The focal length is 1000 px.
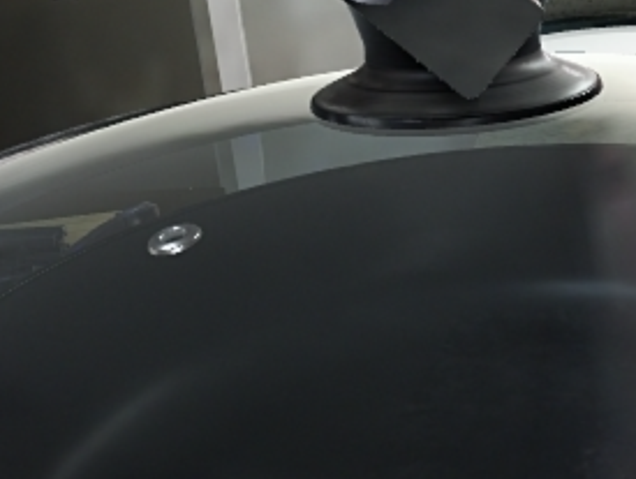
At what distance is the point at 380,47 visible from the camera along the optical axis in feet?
0.64

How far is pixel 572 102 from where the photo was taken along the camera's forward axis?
0.611 feet

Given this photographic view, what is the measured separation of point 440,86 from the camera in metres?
0.19

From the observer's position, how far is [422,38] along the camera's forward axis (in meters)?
0.18

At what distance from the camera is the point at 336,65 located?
130.9 centimetres
